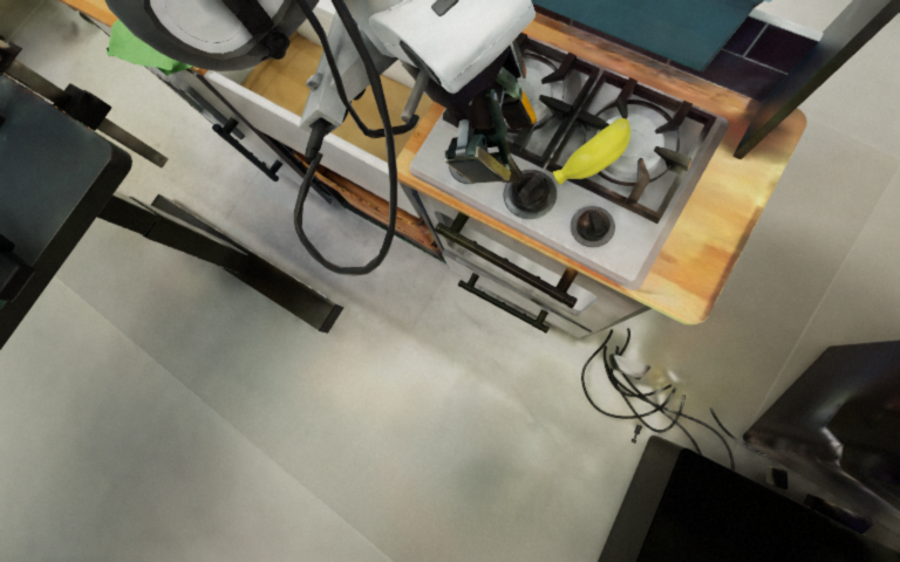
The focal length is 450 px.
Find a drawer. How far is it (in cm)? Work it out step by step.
Location: (454, 264)
Endpoints: (448, 266), (578, 337)
Span in pixels = sqrt((578 - 448)^2 + (337 - 266)^2) = 148 px
Actual span ≈ 33.3 cm
Distance from the camera = focal length * actual span / span in pixels = 450 * 33.3 / 148 = 101.2 cm
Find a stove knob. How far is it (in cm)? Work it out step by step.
Location: (525, 192)
Endpoints: (516, 207), (544, 178)
Span in pixels = sqrt((544 - 516)^2 + (207 - 178)^2) = 40 px
Actual span ≈ 4.4 cm
Distance from the camera = focal length * actual span / span in pixels = 450 * 4.4 / 40 = 49.5 cm
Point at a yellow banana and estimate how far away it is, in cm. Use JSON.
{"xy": [583, 163], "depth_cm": 46.3}
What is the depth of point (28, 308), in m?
0.45
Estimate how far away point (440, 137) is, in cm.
54.2
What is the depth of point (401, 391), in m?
1.07
